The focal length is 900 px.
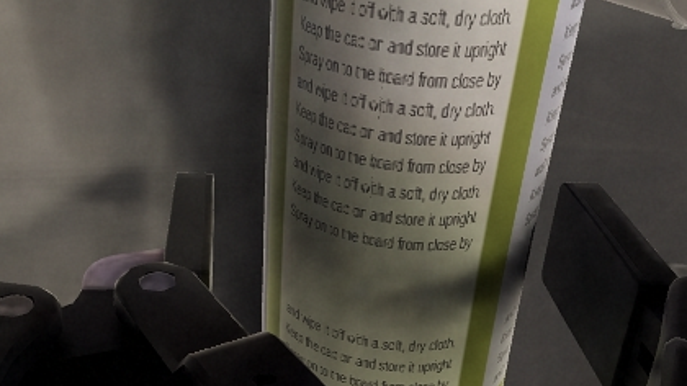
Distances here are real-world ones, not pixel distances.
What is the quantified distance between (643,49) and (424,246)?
0.149m

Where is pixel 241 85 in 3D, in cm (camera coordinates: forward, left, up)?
(18.9, 2.2, 2.3)

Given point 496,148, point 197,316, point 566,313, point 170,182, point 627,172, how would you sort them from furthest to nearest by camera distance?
point 627,172, point 170,182, point 566,313, point 496,148, point 197,316

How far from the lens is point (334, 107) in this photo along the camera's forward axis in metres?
0.138

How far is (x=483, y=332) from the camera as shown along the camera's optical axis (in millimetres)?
161

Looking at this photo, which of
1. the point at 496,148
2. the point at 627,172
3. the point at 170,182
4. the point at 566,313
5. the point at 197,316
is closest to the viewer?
the point at 197,316

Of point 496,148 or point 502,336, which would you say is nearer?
point 496,148

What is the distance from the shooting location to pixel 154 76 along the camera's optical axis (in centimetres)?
17.6

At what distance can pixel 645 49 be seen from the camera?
268 mm

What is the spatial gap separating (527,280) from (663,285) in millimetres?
127

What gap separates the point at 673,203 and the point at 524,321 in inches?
2.69

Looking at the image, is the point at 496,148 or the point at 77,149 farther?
the point at 77,149

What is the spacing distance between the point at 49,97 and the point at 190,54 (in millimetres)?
30

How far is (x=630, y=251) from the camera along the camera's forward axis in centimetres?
14.5

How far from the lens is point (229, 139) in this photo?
19.1cm

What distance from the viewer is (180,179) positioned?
0.512 feet

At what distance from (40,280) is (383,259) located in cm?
7.1

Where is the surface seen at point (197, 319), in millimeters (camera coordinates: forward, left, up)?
(112, 19, -16)

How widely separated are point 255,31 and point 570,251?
7.7cm

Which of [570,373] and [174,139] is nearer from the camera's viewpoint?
[174,139]

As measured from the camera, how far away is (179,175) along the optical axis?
15.7 centimetres

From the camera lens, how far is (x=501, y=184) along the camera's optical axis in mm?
145

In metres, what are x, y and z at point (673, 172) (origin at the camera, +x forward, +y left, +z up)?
(0.292, -0.102, 0.006)
